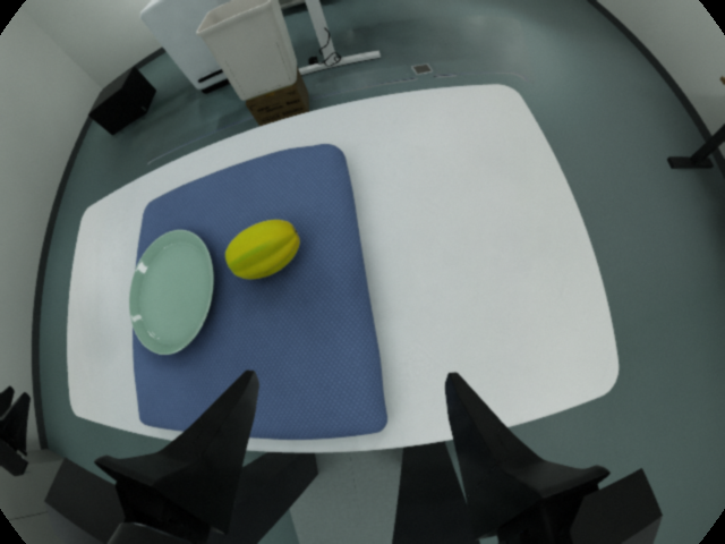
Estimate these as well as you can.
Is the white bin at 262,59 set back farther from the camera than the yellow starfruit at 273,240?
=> yes
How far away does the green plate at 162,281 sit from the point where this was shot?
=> It's roughly 41.9 cm from the lens.
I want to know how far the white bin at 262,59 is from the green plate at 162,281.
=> Just about 117.7 cm.
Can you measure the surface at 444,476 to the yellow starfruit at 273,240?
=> About 66.1 cm.
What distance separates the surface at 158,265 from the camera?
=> The surface at 158,265 sits about 42.8 cm away.
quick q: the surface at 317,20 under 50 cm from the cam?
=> no
